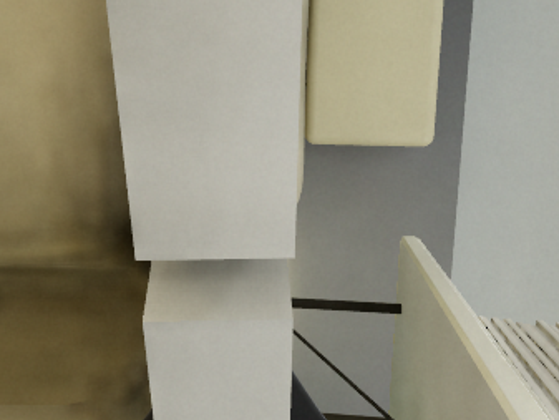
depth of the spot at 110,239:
0.125 meters.
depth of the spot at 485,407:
0.706 meters.
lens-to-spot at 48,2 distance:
0.118 meters.
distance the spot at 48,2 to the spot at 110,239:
0.049 meters.
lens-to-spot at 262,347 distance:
0.043 meters.
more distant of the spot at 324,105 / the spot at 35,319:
The spot at 324,105.
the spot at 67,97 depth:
0.118 meters.
